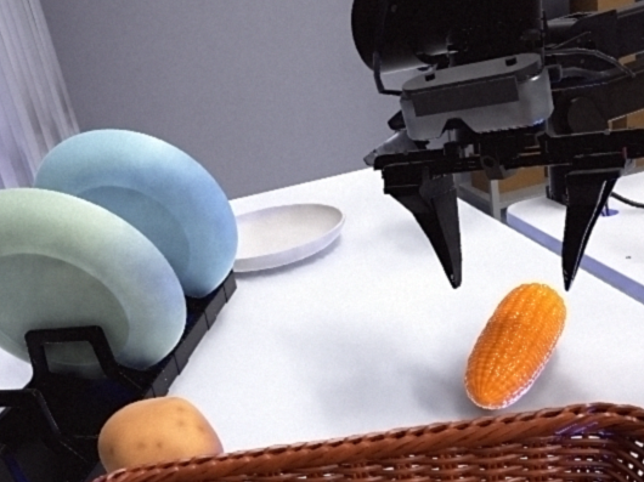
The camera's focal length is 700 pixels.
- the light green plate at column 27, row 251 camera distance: 48.8 cm
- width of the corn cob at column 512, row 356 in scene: 4.7 cm
